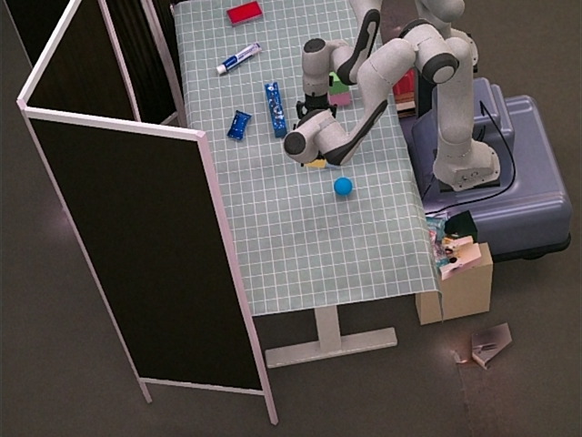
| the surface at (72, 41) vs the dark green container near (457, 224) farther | the dark green container near (457, 224) |
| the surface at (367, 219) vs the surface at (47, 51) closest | the surface at (47, 51) |
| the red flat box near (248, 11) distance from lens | 4.7 meters |
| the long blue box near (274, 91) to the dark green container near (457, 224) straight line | 0.8 meters |
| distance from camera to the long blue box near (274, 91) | 4.4 meters |
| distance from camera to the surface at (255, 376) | 4.2 meters |
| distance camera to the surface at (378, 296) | 4.0 meters |
